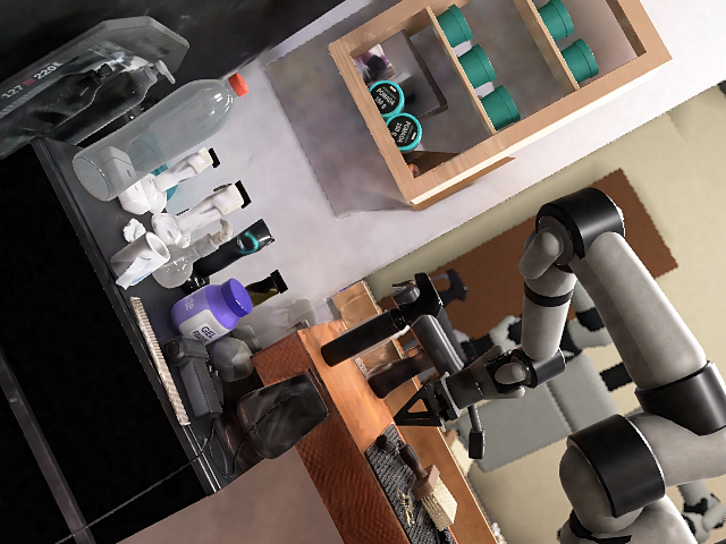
what depth is the clear water bottle @ [137, 159] at
A rough figure will do. -> Roughly 111 cm.
depth of the spot at [19, 180]
A rough figure will do. -> 109 cm or so.
Give the depth of the cream neck brush @ [438, 494] relative to the camera. A rough figure will do. -> It's 123 cm away.
